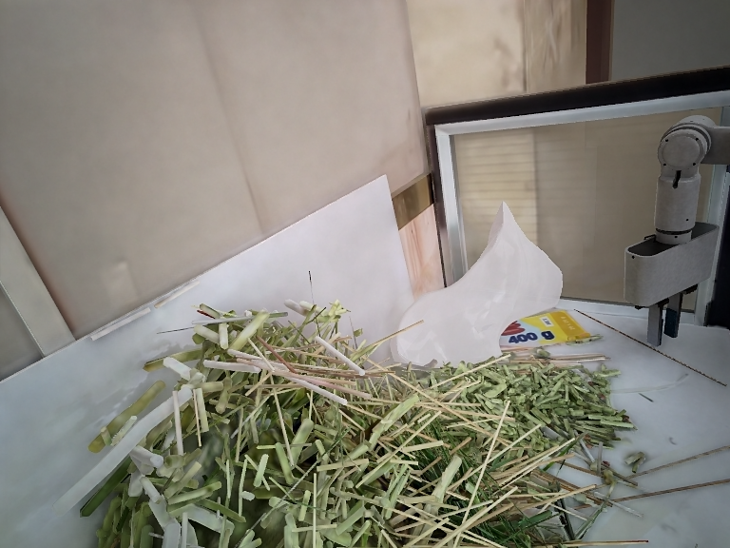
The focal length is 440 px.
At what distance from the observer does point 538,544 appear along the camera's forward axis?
482 millimetres

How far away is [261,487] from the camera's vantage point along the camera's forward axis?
0.357m

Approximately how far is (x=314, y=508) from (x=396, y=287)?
581 millimetres

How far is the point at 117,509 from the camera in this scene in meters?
0.421

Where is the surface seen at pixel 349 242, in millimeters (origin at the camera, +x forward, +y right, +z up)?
(754, -27, 55)

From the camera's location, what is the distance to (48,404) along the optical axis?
1.305 feet

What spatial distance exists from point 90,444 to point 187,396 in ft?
0.335

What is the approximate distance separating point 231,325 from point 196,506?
0.535 feet

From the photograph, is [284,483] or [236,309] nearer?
[284,483]

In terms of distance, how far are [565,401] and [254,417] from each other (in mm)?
502

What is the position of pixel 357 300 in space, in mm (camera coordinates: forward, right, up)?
(781, -13, -47)

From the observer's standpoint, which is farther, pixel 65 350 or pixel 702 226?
pixel 702 226

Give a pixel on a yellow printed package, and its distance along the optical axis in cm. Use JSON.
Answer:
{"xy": [557, 322], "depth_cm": 90.9}

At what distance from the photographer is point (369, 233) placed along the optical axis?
802 mm

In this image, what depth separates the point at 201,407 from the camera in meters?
0.368

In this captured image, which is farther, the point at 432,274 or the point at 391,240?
the point at 432,274

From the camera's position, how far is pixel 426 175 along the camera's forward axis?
3.234 feet

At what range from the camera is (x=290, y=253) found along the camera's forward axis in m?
0.640
